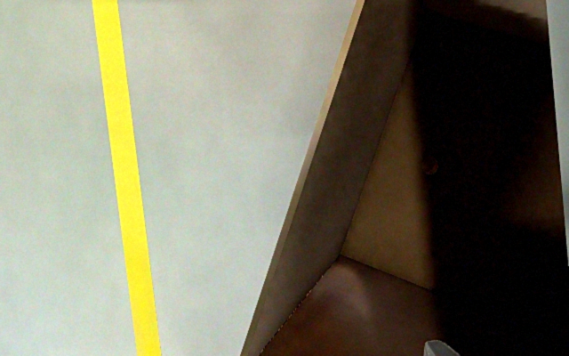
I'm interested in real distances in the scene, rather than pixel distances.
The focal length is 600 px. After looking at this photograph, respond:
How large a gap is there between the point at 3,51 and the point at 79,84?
6.62 inches

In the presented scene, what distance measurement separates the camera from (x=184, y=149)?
1008mm

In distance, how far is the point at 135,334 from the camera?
1.073 meters

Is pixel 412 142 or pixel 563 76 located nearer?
pixel 563 76

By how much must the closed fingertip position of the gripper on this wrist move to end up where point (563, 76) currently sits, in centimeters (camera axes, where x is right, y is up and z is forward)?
(5.9, 5.8, 1.7)

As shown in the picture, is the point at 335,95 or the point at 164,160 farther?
the point at 164,160

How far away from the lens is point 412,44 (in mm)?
862

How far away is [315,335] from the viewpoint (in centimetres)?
63.4

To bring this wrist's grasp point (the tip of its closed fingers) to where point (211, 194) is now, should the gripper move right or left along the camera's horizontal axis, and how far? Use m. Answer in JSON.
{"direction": "left", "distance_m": 0.122}

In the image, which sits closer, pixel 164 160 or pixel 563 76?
pixel 563 76

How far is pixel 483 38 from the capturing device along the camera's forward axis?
85.5 centimetres

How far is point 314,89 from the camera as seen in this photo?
937 mm

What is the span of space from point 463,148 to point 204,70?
0.428 metres

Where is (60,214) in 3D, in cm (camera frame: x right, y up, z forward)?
(-40.5, -6.5, 108.9)

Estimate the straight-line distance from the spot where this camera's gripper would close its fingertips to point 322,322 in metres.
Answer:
0.577

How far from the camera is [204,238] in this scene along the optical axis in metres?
1.016

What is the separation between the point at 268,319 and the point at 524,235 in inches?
19.21

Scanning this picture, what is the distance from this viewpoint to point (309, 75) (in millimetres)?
936

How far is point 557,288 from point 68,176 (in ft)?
2.707

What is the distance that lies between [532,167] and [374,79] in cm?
34.9

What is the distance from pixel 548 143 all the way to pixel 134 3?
68.6 centimetres

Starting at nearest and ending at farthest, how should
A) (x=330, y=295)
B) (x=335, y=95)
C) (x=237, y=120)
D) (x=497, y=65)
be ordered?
1. (x=335, y=95)
2. (x=330, y=295)
3. (x=497, y=65)
4. (x=237, y=120)

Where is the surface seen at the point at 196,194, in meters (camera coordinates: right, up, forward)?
(-0.149, -0.028, 1.011)

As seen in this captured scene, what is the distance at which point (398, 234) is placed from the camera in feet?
3.013

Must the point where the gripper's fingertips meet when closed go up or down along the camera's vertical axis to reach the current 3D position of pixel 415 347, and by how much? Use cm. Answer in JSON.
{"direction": "down", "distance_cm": 15.7}

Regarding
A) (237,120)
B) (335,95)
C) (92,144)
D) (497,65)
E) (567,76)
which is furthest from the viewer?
(92,144)

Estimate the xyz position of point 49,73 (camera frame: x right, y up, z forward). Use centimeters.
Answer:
(-41.6, 18.5, 106.4)
